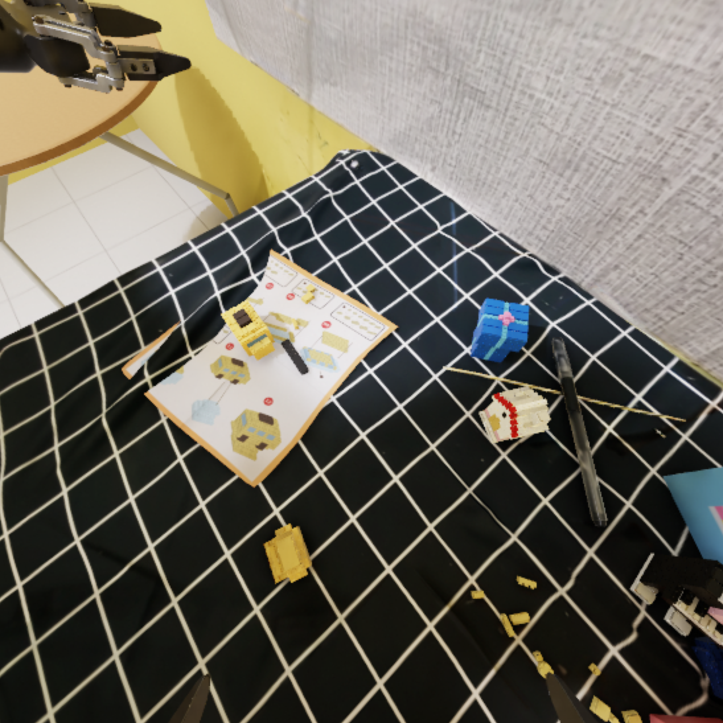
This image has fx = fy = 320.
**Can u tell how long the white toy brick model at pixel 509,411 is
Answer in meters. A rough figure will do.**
Roughly 0.05 meters.

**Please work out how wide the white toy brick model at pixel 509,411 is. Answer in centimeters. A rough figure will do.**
Roughly 3 centimeters.

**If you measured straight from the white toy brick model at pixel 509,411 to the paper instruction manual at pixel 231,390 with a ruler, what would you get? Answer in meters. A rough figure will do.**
Roughly 0.23 meters.

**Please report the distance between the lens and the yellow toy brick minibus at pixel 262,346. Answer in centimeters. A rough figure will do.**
Roughly 28 centimeters.

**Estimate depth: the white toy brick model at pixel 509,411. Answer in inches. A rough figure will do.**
Roughly 9 inches.

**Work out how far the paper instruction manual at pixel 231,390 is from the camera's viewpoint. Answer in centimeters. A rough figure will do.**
Roughly 29 centimeters.

